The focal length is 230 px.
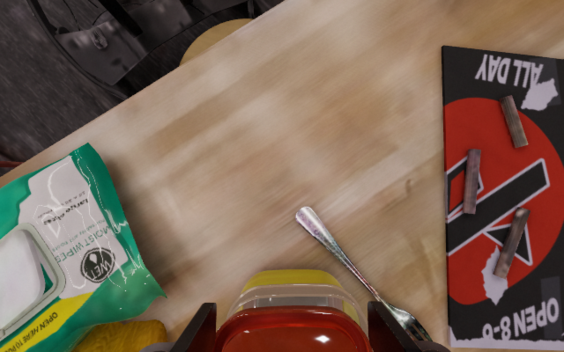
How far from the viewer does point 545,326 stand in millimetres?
230

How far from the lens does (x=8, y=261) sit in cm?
18.3

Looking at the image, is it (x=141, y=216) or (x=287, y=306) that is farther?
(x=141, y=216)

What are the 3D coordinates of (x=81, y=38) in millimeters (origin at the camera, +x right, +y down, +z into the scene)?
(-891, -613, 1004)

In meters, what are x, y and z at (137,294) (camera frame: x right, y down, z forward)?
(-0.124, 0.102, 0.194)

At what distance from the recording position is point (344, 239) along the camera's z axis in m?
0.239

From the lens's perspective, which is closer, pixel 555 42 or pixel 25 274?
pixel 25 274

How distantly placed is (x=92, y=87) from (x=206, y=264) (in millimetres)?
1488

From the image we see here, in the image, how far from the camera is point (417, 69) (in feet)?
0.814

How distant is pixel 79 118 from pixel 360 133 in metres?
1.552

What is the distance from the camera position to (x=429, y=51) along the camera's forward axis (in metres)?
0.249

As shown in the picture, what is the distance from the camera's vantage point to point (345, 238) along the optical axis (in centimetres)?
24.0

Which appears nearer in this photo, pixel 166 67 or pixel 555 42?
pixel 555 42

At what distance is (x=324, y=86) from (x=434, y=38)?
0.133 metres

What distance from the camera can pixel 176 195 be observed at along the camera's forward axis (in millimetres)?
242

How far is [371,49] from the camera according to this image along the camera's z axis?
24.9 cm

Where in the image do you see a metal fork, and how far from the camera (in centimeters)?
(319, 231), 23.5 centimeters

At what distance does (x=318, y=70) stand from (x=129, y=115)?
21.2 centimetres
